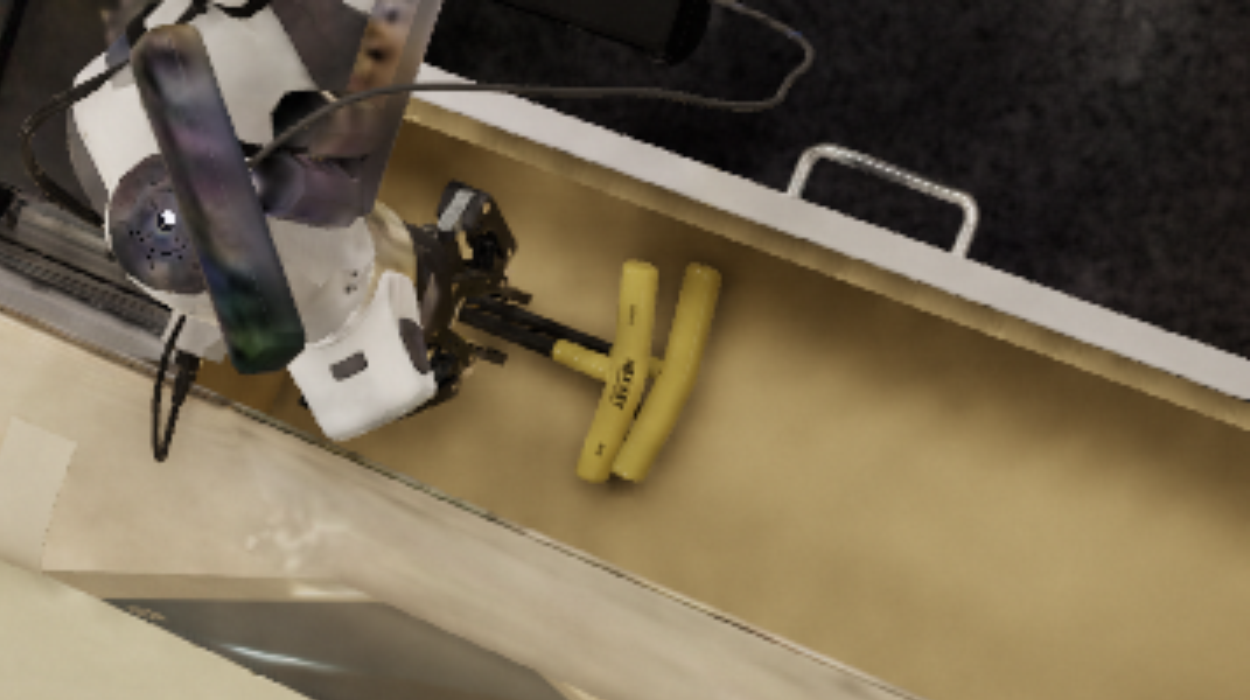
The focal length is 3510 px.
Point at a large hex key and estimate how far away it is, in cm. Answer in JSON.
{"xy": [628, 460], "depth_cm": 198.9}
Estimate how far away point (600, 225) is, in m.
2.03
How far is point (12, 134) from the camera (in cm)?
216.7
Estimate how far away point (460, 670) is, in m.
1.78
